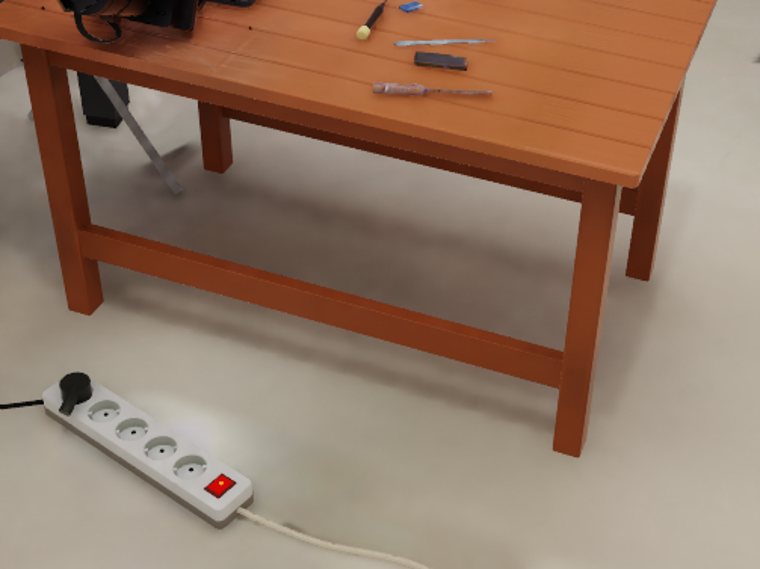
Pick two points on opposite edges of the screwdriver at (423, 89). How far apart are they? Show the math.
True size ≈ 12.6 cm
Endpoints: (373, 87), (492, 92)
Size in pixels = √((492 − 373)² + (92 − 87)²) = 119 px
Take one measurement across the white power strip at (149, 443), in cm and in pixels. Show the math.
True size ≈ 6.4 cm
Endpoints: (131, 472), (162, 425)
Size in pixels = √((162 − 131)² + (472 − 425)²) = 56 px
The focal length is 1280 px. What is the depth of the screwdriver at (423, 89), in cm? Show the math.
Depth = focal length × true size ÷ size in pixels = 1280 × 12.6 ÷ 119 = 135.5 cm
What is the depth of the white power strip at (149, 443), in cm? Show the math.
Depth = focal length × true size ÷ size in pixels = 1280 × 6.4 ÷ 56 = 146.3 cm
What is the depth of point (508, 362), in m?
1.510
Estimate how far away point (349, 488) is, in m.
1.498
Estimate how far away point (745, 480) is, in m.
1.539
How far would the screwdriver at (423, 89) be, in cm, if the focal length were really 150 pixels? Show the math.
Depth = focal length × true size ÷ size in pixels = 150 × 12.6 ÷ 119 = 15.9 cm
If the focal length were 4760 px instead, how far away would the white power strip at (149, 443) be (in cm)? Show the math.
Depth = focal length × true size ÷ size in pixels = 4760 × 6.4 ÷ 56 = 544.0 cm
